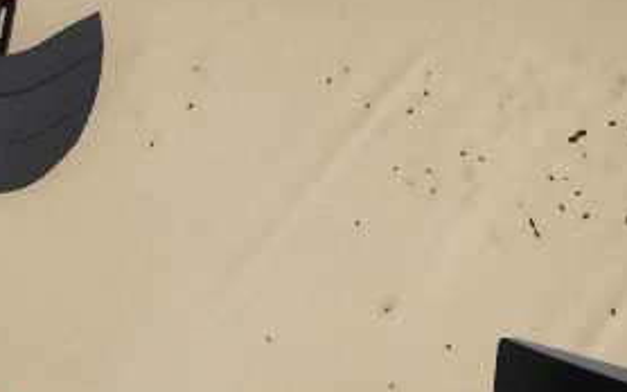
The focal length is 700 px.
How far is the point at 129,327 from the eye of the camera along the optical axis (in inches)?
9.30

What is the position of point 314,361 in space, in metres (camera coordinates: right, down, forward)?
(-0.001, 0.054, 0.245)

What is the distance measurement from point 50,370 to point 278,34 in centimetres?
13.8

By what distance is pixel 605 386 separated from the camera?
93 mm

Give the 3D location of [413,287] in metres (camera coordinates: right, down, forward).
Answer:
(0.032, 0.030, 0.250)

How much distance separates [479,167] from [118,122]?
0.411 ft

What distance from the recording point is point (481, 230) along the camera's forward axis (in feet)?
0.832

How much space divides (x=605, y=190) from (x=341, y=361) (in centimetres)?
10.7

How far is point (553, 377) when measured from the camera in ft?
0.344

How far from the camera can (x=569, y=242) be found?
0.257 m

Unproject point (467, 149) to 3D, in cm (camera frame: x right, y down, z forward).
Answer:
(5.2, -1.7, 25.3)

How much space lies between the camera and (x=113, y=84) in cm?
23.5

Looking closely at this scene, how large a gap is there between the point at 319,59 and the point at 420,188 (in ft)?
0.184

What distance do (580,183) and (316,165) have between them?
0.296 ft

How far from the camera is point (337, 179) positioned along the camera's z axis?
0.246 meters

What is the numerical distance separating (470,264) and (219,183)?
8.9cm

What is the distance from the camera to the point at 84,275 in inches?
9.21

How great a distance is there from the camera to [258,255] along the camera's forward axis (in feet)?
0.796
